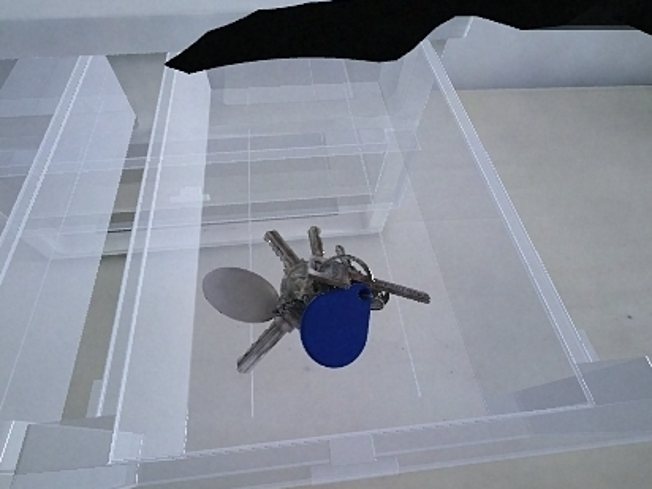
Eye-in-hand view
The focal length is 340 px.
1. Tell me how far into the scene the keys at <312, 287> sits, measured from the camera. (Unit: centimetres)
It's 16.0 centimetres away.
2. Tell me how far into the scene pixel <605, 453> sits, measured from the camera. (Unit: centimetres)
It's 28.2 centimetres away.
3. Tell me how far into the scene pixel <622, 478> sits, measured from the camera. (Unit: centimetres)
It's 27.3 centimetres away.
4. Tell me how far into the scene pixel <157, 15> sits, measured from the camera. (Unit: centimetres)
It's 15.1 centimetres away.
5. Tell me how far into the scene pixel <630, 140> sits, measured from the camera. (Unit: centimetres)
It's 47.8 centimetres away.
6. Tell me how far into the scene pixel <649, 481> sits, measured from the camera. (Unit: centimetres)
It's 27.3 centimetres away.
